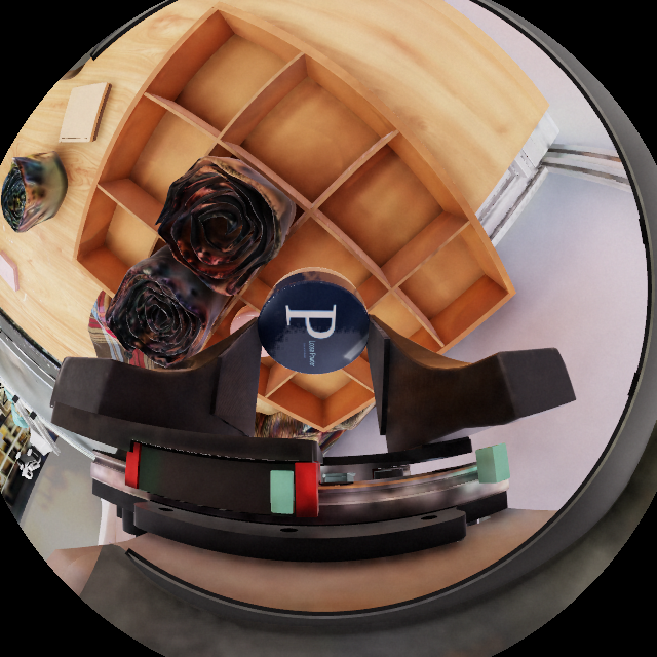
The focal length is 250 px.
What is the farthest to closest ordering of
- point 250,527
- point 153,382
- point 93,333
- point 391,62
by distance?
point 93,333 > point 391,62 > point 153,382 > point 250,527

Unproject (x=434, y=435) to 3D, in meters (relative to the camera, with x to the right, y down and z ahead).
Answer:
(0.030, 0.031, 0.064)

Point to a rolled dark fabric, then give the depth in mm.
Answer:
(206, 216), 133 mm

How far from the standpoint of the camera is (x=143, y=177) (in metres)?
0.159

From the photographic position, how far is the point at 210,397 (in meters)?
0.080

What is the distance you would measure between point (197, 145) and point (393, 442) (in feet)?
0.828

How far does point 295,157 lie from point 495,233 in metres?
0.251

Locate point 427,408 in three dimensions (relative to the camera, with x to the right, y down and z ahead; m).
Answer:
(0.030, 0.024, 0.069)

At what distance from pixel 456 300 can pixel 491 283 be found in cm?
4.2

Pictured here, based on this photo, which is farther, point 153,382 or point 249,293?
point 249,293

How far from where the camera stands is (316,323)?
137 millimetres

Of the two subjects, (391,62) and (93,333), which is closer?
(391,62)

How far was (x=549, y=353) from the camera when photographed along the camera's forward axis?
3.7 cm

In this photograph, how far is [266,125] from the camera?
14.9 cm

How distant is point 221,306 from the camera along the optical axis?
0.193 meters

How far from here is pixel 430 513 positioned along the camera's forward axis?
0.096 ft

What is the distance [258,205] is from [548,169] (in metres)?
0.354

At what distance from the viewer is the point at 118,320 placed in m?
0.149
